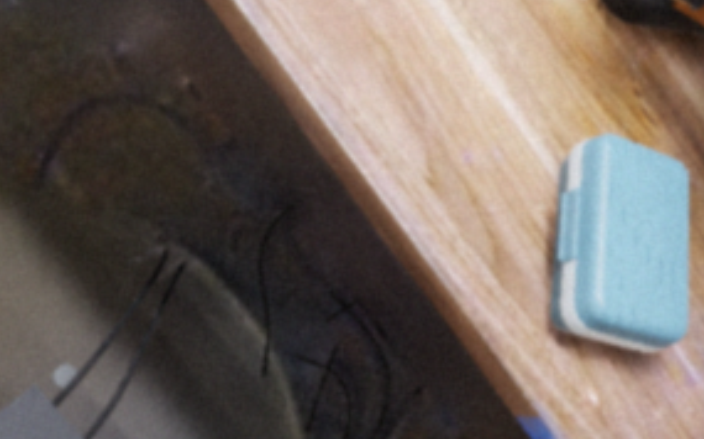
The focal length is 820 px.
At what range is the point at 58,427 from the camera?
2.727 feet

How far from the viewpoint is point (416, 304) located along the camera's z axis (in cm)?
142.9

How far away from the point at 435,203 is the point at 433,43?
0.101m

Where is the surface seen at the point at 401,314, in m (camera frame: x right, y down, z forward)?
(0.088, 0.164, 1.412)

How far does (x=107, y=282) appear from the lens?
48.87 inches

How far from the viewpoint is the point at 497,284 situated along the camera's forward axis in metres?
0.461

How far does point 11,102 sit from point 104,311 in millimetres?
332

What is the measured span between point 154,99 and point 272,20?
94.0 cm

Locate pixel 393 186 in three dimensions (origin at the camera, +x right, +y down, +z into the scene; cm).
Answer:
(2.4, -1.8, 45.2)

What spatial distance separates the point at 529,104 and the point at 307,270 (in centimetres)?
89.2

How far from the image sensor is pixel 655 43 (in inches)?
22.56

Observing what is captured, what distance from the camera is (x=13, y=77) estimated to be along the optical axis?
4.183 feet

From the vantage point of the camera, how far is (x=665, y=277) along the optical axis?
0.450 metres

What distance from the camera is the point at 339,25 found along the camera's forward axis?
0.467 m
